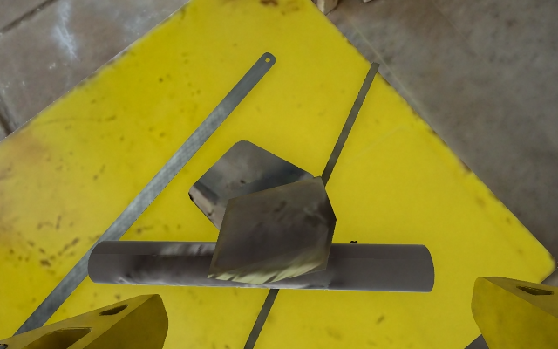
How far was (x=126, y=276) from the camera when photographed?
0.634 feet

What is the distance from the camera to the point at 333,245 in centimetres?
19.2

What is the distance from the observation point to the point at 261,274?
6.62 inches

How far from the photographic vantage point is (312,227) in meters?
0.159

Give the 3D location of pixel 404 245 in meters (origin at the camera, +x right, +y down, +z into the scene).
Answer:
(0.083, 0.047, 0.190)

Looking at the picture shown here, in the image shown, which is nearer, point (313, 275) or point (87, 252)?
point (313, 275)

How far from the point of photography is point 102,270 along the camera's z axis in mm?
194

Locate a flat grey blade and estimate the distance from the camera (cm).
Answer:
(120,222), 22.7 cm

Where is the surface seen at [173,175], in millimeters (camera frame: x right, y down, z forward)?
(-84, 1, 230)

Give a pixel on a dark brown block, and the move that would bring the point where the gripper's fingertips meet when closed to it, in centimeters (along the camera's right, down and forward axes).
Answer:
[285,215], offset (-0.6, -1.6, 7.6)

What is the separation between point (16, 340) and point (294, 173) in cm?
15.9

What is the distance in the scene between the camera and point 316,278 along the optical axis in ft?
0.596

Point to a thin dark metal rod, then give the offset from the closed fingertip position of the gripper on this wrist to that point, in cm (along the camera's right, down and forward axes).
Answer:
(343, 133), offset (4.0, -7.0, 13.5)

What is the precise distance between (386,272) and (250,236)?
0.286 feet

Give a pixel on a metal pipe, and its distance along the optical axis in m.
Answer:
[149, 269], 0.191 m

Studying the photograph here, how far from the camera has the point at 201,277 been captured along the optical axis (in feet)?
0.618

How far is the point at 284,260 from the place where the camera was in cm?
16.0

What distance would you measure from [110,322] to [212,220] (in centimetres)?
13.1
